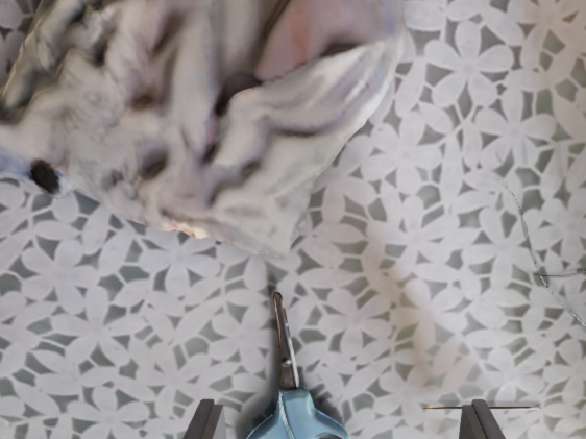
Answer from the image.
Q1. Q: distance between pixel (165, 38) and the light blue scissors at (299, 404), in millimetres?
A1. 158 millimetres

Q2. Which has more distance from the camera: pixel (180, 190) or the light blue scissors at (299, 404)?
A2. the light blue scissors at (299, 404)

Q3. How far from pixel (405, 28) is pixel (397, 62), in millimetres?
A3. 12 millimetres

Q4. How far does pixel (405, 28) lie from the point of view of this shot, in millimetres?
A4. 145 millimetres

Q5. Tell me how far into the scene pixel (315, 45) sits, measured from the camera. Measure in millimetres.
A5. 139 millimetres

